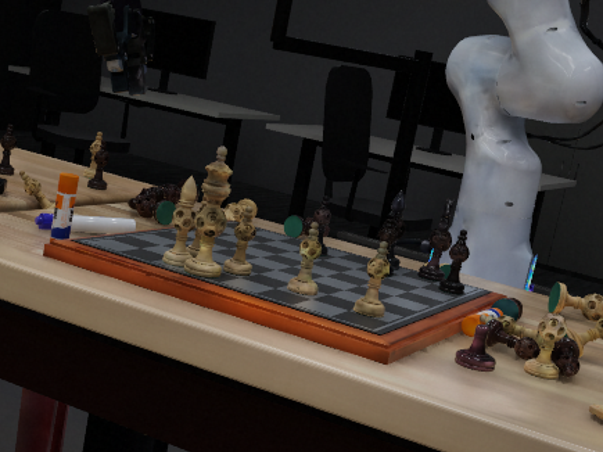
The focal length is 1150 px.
Operator: how far away is the spot at pixel column 408, row 304 from the camera in this shot
Round it.
Robot: 115 centimeters
Operator: Need depth of the orange glue stick at column 67, row 210 from the camera. Round it.
Robot: 116 centimeters
Operator: Can you see whether the spot at pixel column 514, row 362 or the spot at pixel column 570, row 121 is farther from the camera?
Robot: The spot at pixel column 570, row 121
Operator: Can you tell how far the spot at pixel column 58, row 237 is from the camera? Round it.
Robot: 117 centimeters
Operator: How far is the spot at pixel column 295, row 297 from the orange glue stick at column 67, row 210? Round it.
Robot: 26 centimeters
Operator: Can you tell how far the spot at pixel column 517, row 58 is from the camera? Round it.
Robot: 161 centimeters
Operator: Is the spot at pixel column 470, row 291 in excess of 64 centimeters from the lens? Write 1 for yes and 0 for no.
Robot: 1
